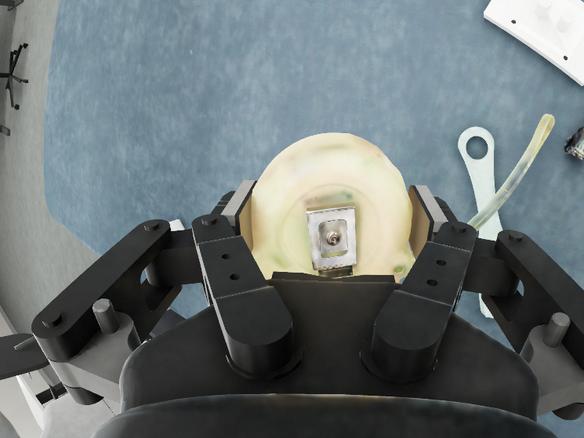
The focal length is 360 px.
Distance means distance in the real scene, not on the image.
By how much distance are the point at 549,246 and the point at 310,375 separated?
272 millimetres

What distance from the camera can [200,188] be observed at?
41.8 cm

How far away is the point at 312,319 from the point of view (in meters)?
0.07

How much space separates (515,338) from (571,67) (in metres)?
0.23

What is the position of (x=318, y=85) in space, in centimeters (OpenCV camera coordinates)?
(2.3, -12.2, 31.3)

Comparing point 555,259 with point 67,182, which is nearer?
point 555,259

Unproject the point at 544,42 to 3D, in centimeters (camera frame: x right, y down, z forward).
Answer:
(18.8, -13.0, 19.7)

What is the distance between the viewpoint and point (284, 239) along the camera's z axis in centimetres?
13.7

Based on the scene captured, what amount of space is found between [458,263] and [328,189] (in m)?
0.06

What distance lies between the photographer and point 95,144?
53.4cm

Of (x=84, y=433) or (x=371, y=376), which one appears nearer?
(x=371, y=376)

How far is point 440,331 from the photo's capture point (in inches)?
2.23

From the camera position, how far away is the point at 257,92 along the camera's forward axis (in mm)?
348

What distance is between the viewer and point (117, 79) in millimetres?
472

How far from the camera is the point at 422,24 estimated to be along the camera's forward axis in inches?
9.93

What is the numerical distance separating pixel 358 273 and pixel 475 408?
0.11m

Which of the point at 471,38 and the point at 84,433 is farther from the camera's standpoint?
the point at 84,433
